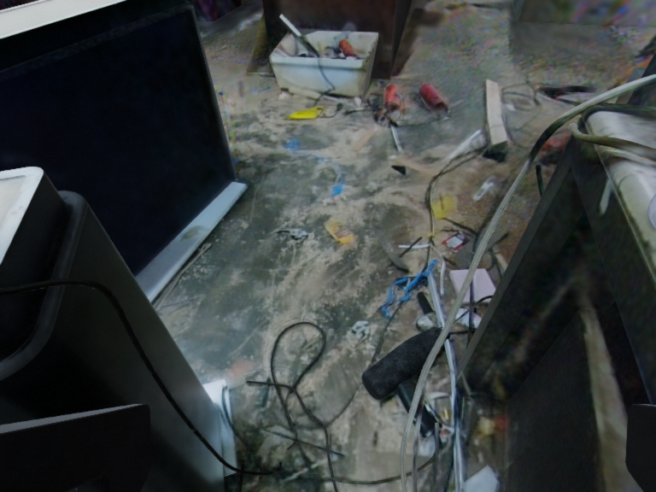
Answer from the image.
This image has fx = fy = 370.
[INFO] point-to-point distance the point at (x=162, y=38)–the long grey strip at (x=180, y=250) (cm): 63.6
[INFO] the long grey strip at (x=180, y=250) camera depth (cm): 123.9
[INFO] the pale wooden slat at (x=500, y=140) depth (cm): 164.7
[INFO] greater camera distance (the point at (x=524, y=401), the black cord at (x=123, y=314)): point at (x=524, y=401)
[INFO] the hose at (x=507, y=200) observed depth (cm): 53.5
[INFO] the point at (x=219, y=172) depth (from camera) (cm): 141.7
[INFO] 3D dist the hose at (x=507, y=200) to the pale wooden slat at (x=500, y=140) (cm): 128.9
[INFO] the point at (x=162, y=38) depth from viewpoint (cm): 102.8
